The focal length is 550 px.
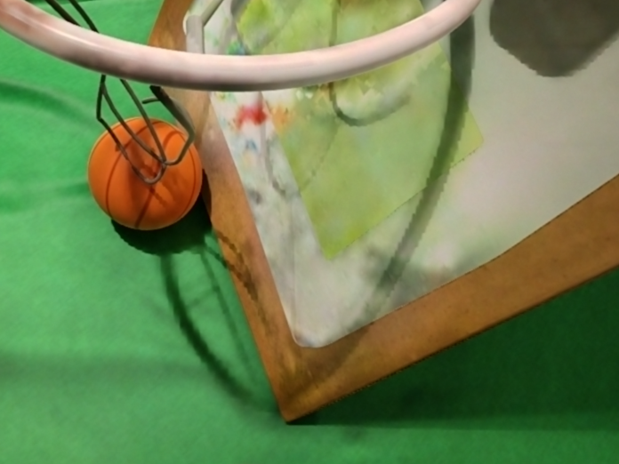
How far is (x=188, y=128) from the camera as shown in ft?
0.47

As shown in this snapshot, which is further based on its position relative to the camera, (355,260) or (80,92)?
(80,92)

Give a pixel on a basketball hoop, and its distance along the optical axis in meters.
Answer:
(418, 217), 0.197 meters

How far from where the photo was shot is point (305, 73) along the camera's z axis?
0.10 meters

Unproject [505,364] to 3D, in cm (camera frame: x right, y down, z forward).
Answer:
(10.9, 7.4, 31.4)

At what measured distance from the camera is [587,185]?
15.3cm

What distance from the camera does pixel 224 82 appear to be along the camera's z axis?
0.10 metres

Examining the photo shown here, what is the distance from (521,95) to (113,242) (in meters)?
0.22

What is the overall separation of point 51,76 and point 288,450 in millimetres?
258

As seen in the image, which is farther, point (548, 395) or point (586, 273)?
point (548, 395)

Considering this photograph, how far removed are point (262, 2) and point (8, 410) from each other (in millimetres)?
231

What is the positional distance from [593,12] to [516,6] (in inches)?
0.87

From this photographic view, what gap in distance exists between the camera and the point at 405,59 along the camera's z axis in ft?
0.63

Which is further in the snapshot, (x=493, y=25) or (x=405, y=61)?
(x=405, y=61)

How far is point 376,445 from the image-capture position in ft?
0.93

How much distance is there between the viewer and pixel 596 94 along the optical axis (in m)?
0.15

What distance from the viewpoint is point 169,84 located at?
0.318ft

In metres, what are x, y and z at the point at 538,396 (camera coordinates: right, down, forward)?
(0.126, 0.092, 0.310)
